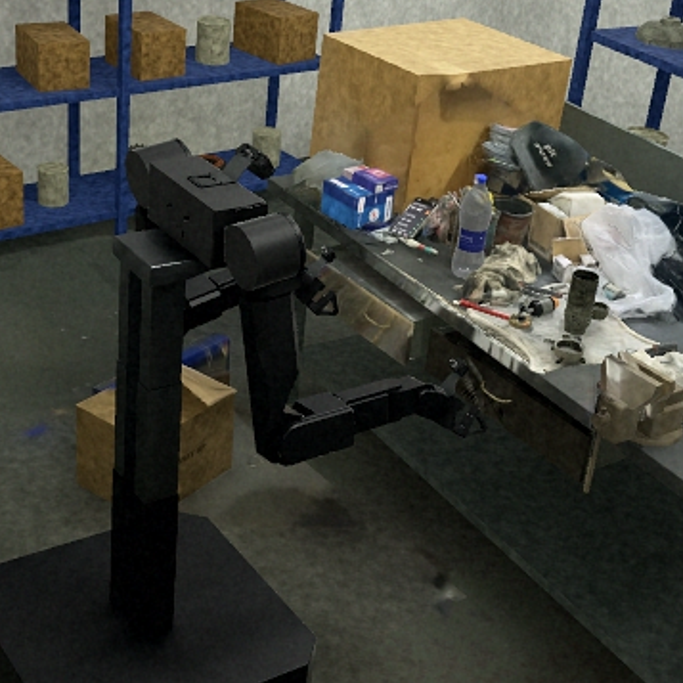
At what distance from the camera does the surface at (213, 180) appear? Tell me briefly.
Answer:
Depth: 2.40 metres.
Camera distance of the grey rag @ (504, 270)? Tell me briefly.
Answer:
3.20 metres, roughly.
For this photo, is the big carton @ (404, 106) or the surface at (431, 393) closer to the camera? Tell me briefly.
Answer:
The surface at (431, 393), by the look of it.
How far off is the surface at (215, 418) from whoever took this picture? Tell me briefly.
Answer:
About 3.60 metres from the camera.
how far is the grey rag @ (504, 270) from the black cap @ (550, 157) in real life
Tell me briefly.
Answer:
Somewhere around 0.42 metres.
Quick one: depth of the black cap @ (550, 157)? Tell me briefly.
Answer:
It's about 3.44 metres away.
